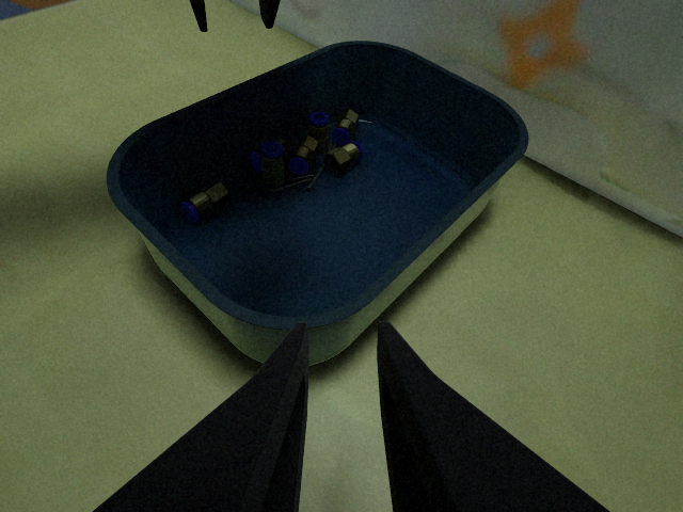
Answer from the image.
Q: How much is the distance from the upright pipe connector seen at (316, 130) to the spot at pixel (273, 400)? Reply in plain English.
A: About 26 cm apart.
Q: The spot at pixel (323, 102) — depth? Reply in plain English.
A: 33 cm or so.
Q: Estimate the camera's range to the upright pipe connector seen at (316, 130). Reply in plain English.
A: Around 31 cm.
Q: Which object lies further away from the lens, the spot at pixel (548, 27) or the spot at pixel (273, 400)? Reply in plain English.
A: the spot at pixel (548, 27)
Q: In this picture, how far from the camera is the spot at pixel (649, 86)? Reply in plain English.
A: Somewhere near 25 cm.
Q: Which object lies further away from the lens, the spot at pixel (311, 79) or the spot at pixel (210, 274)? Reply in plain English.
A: The spot at pixel (311, 79) is farther.
